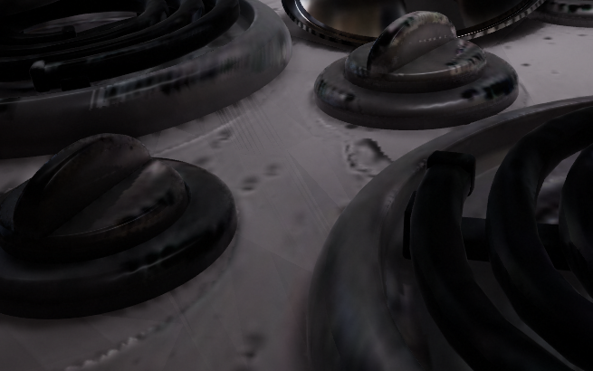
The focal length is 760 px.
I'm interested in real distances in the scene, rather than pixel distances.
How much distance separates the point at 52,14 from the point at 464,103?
14.6cm

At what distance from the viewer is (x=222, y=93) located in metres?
0.198

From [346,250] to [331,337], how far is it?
18mm

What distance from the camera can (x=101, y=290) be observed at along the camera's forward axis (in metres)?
0.124

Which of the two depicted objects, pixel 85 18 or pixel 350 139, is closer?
pixel 350 139

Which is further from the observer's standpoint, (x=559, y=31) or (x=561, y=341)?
(x=559, y=31)

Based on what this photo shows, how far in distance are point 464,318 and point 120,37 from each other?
14.6 cm

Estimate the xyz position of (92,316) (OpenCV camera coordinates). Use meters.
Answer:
(-0.033, 0.021, 0.125)

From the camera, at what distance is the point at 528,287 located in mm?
96

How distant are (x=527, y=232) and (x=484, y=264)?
0.64 inches

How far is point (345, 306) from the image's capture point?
10.4 centimetres

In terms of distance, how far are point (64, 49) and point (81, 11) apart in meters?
0.052

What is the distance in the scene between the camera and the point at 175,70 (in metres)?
0.195

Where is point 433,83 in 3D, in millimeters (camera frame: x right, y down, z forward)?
(32, -24, 179)

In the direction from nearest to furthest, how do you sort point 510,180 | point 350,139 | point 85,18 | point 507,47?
point 510,180 < point 350,139 < point 507,47 < point 85,18

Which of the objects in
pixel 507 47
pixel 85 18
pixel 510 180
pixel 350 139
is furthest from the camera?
pixel 85 18

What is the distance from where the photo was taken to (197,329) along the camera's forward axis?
0.120 meters

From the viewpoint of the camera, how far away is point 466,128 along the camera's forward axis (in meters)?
0.147

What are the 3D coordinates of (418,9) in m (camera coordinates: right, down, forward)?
(0.038, -0.055, 0.236)

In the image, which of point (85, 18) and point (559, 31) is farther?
point (85, 18)

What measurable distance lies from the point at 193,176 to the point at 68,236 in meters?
0.033

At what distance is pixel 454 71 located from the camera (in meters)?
0.180

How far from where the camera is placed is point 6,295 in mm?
126
